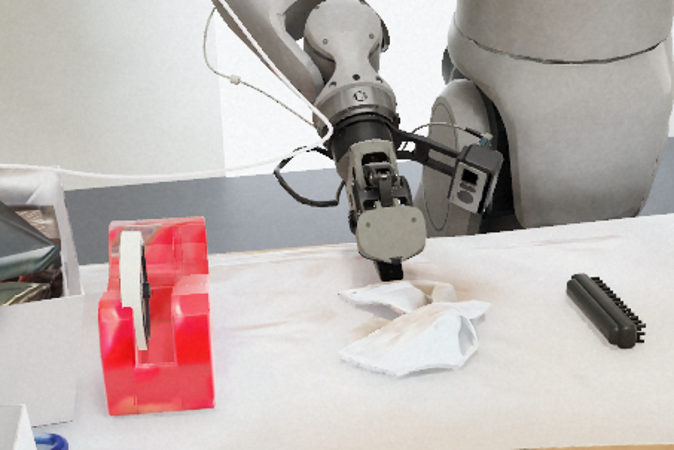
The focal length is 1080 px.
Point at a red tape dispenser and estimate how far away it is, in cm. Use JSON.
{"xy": [168, 358], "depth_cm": 80.6}
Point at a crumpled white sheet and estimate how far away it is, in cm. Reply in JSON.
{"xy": [406, 346], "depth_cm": 81.9}
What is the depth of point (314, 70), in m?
1.019
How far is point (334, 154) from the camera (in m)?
0.991
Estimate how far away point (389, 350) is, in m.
0.819
